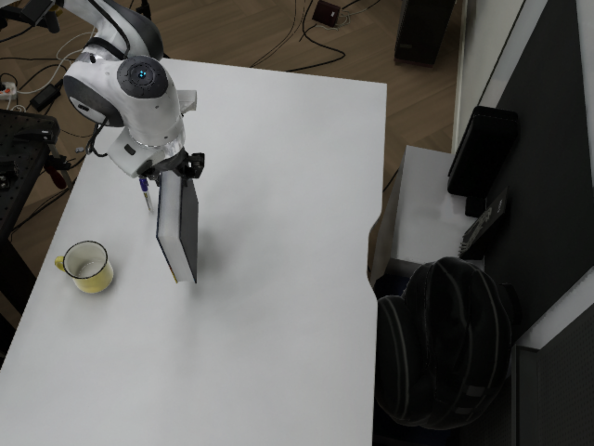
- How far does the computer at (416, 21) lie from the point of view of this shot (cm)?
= 261
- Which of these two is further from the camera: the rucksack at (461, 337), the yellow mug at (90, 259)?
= yellow mug
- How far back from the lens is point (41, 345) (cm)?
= 127
